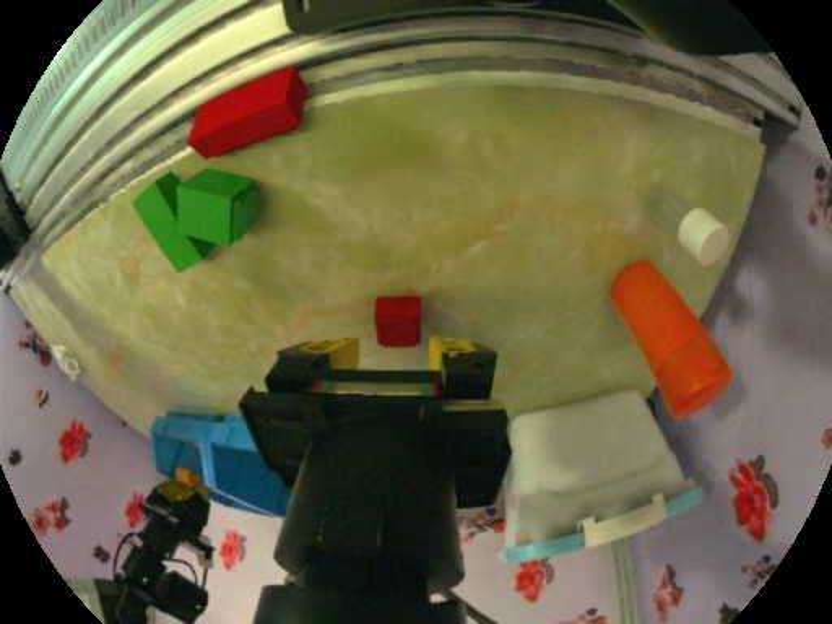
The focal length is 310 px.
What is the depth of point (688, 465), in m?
0.29
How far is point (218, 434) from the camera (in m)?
0.33
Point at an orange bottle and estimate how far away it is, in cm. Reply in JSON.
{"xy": [641, 288], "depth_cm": 17.8}
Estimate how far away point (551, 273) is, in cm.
20.7
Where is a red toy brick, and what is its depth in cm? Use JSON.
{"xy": [281, 90], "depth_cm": 11.0}
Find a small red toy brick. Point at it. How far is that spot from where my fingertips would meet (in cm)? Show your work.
Where the fingertips would meet: pixel (393, 343), depth ≈ 19.8 cm
Small red toy brick: pixel (407, 309), depth ≈ 21.1 cm
Ahead = object depth − fingertip depth = 21.1 − 19.8 = 1.3 cm
Right of the fingertips ≈ 0.8 cm
Down from the fingertips ≈ -2.2 cm
Straight-line distance = √(ahead² + right² + down²) = √(1.3² + 0.8² + (-2.2)²) = 2.7 cm
